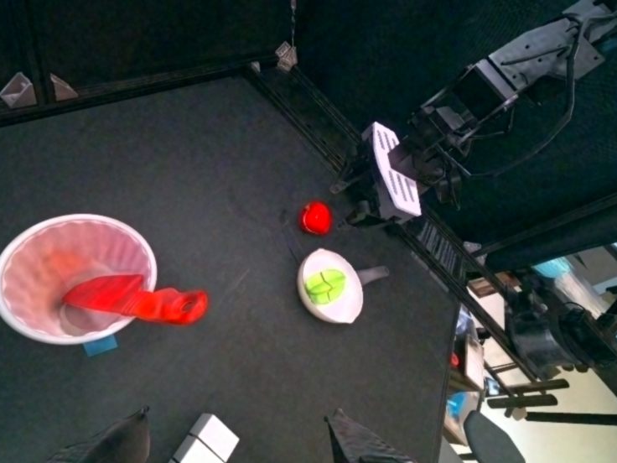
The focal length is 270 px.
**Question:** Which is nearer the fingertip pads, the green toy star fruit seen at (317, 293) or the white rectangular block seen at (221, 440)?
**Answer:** Of the green toy star fruit seen at (317, 293) and the white rectangular block seen at (221, 440), the one the claw is nearest to is the white rectangular block.

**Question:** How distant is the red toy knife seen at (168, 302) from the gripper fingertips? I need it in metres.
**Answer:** The distance separating the red toy knife seen at (168, 302) from the fingertips is 0.111 metres.

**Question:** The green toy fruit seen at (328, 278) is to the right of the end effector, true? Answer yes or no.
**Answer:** Yes.

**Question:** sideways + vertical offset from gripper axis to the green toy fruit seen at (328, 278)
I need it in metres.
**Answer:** To line the gripper up with the green toy fruit seen at (328, 278) in its own frame, it should move 0.096 metres right and 0.031 metres down.

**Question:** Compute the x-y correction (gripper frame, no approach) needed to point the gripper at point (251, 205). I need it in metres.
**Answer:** The sideways and vertical offset from the gripper's axis to point (251, 205) is 0.026 metres left and 0.081 metres up.

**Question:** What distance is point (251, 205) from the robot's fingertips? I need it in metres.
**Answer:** The gap from the gripper tips to point (251, 205) is around 0.386 metres.

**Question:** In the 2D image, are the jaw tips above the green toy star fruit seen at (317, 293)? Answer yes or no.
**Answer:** No.

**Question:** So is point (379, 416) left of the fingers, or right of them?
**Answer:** Compared with the jaws, point (379, 416) is off to the right.

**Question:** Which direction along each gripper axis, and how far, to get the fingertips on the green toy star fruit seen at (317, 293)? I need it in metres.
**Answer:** In the gripper frame, the offset from the fingertips to the green toy star fruit seen at (317, 293) is 0.076 metres right, 0.050 metres down and 0.303 metres forward.

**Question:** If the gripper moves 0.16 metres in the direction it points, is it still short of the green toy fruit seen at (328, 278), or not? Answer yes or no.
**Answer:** Yes.

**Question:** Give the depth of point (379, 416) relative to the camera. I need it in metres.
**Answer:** Seen from the camera, point (379, 416) lies at a depth of 0.396 metres.

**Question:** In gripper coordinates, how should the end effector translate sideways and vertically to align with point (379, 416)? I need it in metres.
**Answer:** The sideways and vertical offset from the gripper's axis to point (379, 416) is 0.166 metres right and 0.226 metres down.

